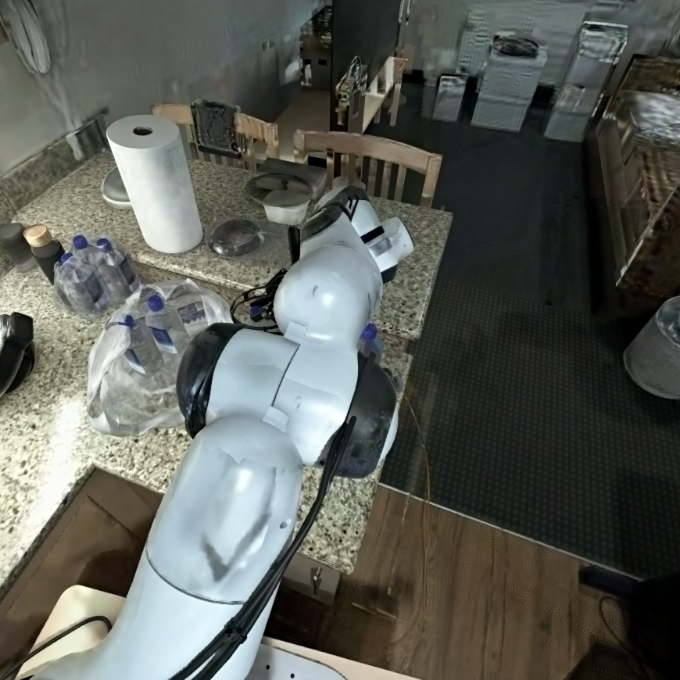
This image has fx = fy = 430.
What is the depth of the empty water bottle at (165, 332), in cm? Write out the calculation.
True span ≈ 7.1 cm
Edge pixels: (155, 338), (183, 324)
Apparent span = √((183 − 155)² + (338 − 324)²) = 31 px
Distance from the camera = focal length × true span / apparent span = 430 × 7.1 / 31 = 98.5 cm
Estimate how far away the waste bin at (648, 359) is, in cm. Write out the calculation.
True span ≈ 44.0 cm
Edge pixels: (667, 300), (667, 398)
Apparent span = 398 − 300 = 98 px
Distance from the camera = focal length × true span / apparent span = 430 × 44.0 / 98 = 193.1 cm
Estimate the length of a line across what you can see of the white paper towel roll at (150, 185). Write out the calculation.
True span ≈ 15.5 cm
Edge pixels: (127, 193), (188, 173)
Apparent span = √((188 − 127)² + (193 − 173)²) = 64 px
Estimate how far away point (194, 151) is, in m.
1.605
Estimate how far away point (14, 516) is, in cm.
82.4
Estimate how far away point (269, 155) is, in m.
1.459
